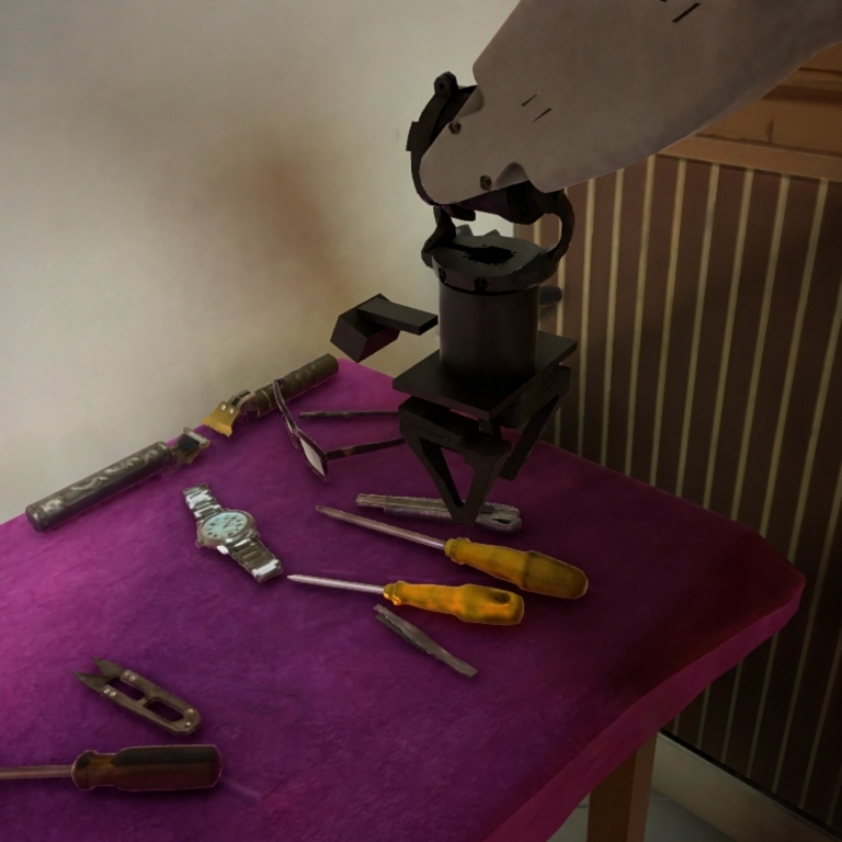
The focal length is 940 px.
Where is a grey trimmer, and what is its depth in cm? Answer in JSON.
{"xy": [91, 489], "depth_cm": 71.0}
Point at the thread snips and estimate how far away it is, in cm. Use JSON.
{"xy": [109, 691], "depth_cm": 55.3}
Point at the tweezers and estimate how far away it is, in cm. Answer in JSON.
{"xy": [412, 638], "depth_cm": 57.8}
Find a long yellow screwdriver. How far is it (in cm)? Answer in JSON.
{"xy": [504, 566], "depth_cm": 61.4}
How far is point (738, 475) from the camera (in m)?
1.049
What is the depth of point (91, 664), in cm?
58.1
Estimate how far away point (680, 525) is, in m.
0.672
